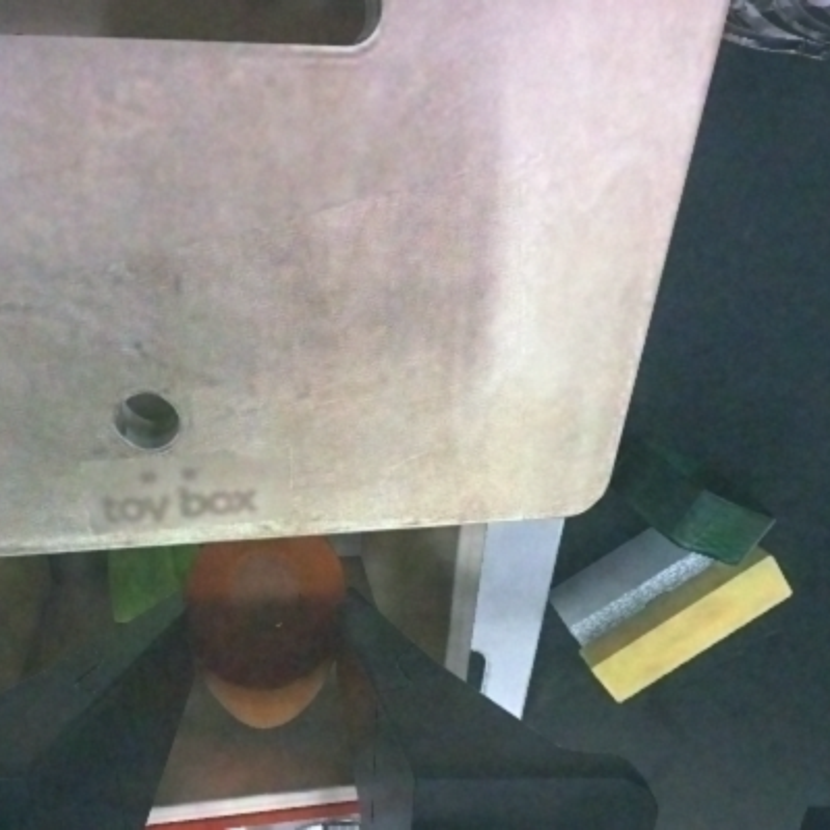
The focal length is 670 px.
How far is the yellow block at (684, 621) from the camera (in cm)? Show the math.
Real size: about 7.5 cm
Edges: (597, 676), (775, 564)
Apparent size = sqrt((775 - 597)^2 + (676 - 564)^2) = 210 px
Depth = focal length * real size / apparent size = 670 * 7.5 / 210 = 23.9 cm
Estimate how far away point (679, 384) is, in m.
0.239
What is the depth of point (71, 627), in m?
0.201
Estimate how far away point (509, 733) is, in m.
0.086
